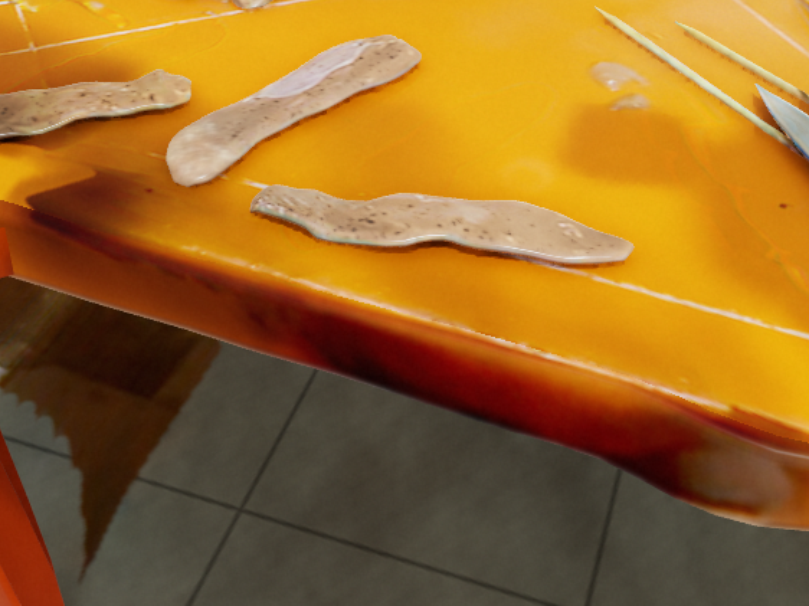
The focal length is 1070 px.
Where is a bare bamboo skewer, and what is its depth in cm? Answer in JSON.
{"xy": [707, 39], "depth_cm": 48.5}
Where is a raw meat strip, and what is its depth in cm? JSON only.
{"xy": [349, 220], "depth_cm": 38.5}
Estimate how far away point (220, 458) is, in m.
1.217
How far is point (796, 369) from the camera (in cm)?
34.4
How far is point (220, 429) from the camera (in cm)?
124.7
